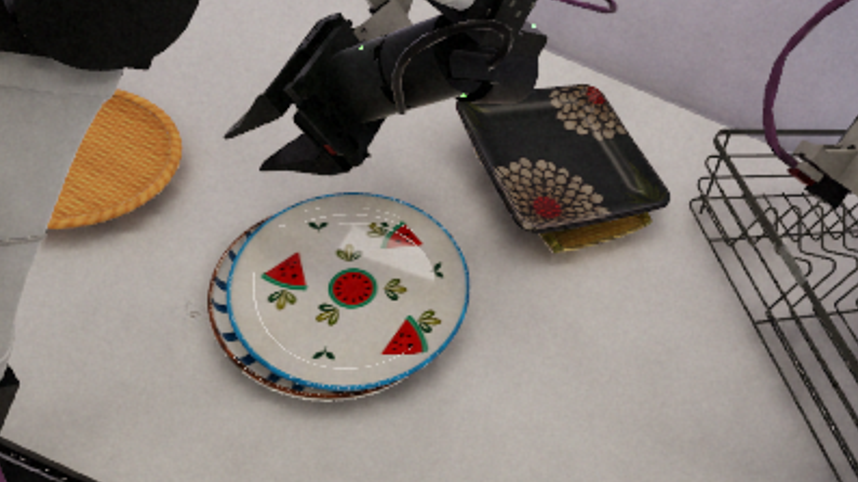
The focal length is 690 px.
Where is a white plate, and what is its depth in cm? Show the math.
Location: (357, 271)
Edges: (226, 291), (471, 291)
Span in pixels = 471 − 226 = 245 px
Real span ≈ 20.3 cm
Distance = focal length × real span ÷ span in pixels = 690 × 20.3 ÷ 245 = 57.2 cm
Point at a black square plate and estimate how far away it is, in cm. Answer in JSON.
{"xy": [584, 165], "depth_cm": 76.3}
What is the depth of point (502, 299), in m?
0.655
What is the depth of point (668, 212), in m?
0.798
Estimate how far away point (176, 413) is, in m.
0.509
